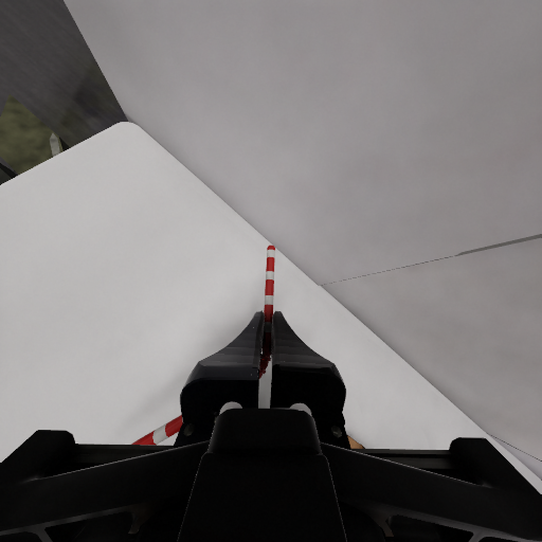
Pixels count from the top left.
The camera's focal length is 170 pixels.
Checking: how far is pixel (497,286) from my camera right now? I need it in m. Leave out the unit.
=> 0.110
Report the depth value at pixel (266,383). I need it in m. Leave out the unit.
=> 0.231
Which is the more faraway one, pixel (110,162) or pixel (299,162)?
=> pixel (110,162)
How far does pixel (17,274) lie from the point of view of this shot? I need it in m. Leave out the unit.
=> 0.192
